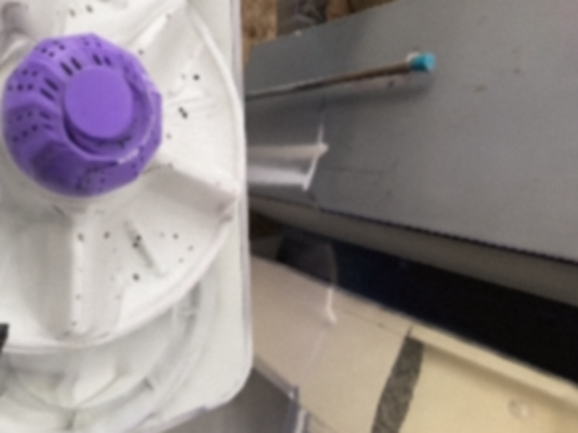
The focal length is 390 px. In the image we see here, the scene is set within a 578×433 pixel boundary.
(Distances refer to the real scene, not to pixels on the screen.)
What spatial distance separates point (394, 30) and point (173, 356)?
2.574ft

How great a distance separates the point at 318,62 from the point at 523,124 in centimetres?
46.9

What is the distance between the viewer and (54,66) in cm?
16.8

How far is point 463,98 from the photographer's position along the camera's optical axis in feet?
2.465

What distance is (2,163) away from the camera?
19.3cm

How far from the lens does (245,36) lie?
1.199 meters

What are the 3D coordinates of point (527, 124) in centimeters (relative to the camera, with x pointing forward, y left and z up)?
(68.3, -29.5, 13.5)

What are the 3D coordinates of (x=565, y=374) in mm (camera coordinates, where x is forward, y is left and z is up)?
(915, -433, -270)

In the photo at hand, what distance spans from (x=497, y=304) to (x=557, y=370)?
137 mm

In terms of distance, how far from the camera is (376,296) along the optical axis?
3.799ft

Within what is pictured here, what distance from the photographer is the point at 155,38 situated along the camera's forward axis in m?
0.261

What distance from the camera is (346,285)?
1218 millimetres

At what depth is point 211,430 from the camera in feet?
4.412

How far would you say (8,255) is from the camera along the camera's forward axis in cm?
21.9

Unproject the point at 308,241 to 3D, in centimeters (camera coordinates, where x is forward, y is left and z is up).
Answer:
(134.6, -1.7, -7.1)

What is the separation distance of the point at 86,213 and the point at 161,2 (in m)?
0.169

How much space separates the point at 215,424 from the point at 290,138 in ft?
3.283
